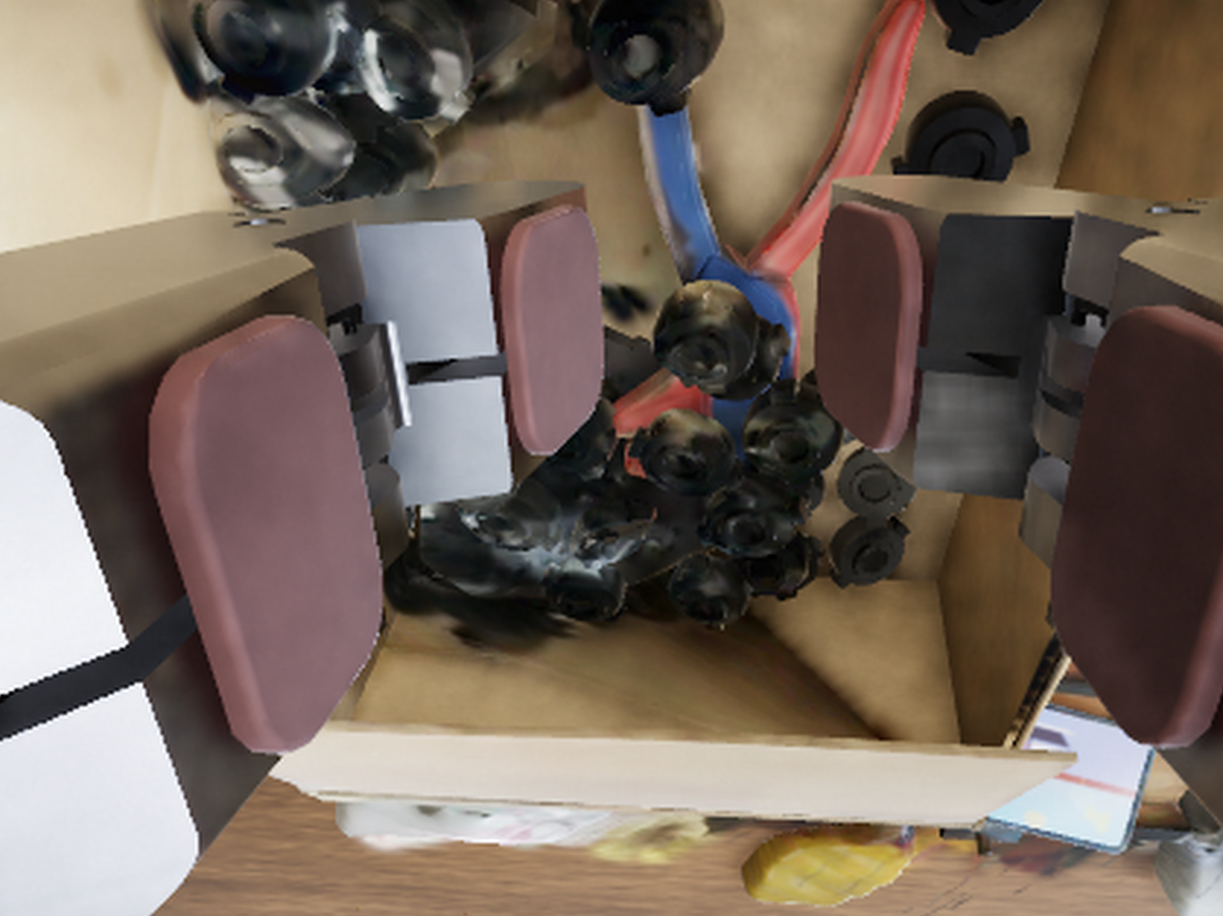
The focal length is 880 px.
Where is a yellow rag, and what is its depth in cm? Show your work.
Location: (827, 862)
Opposite edges: (741, 864), (907, 864)
Apparent size = 907 − 741 = 166 px
Actual size ≈ 13.2 cm
Depth = focal length × actual size / apparent size = 880 × 13.2 / 166 = 70.0 cm
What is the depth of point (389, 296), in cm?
9.8
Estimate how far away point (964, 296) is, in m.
0.10
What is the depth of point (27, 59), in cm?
20.7
